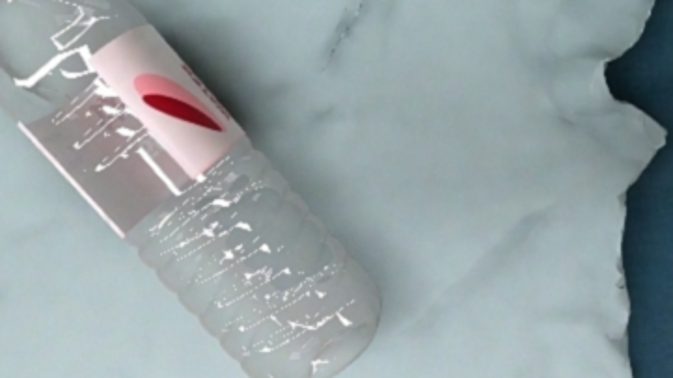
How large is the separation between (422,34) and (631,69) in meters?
0.10

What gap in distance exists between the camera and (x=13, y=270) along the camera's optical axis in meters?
0.44

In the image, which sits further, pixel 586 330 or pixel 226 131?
pixel 586 330

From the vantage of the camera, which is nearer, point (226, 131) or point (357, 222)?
point (226, 131)

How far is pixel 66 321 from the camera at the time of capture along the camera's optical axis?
44.5 centimetres

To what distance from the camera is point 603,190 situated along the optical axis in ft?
1.26

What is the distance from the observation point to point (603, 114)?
0.38 m

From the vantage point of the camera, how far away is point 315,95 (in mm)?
403

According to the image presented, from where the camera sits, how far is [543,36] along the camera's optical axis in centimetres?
38.7

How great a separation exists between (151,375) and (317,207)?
121 millimetres

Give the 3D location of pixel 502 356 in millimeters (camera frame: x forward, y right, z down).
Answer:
(428, 80, 81)

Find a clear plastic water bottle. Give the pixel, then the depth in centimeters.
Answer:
(123, 135), 35.3 centimeters

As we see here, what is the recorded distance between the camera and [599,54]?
0.37 m

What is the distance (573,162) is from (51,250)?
0.24 meters

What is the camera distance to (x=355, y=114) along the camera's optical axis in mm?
398

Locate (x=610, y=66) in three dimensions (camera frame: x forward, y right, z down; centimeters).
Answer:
(39.3, 12.3, -5.5)

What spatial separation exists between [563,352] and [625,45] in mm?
149
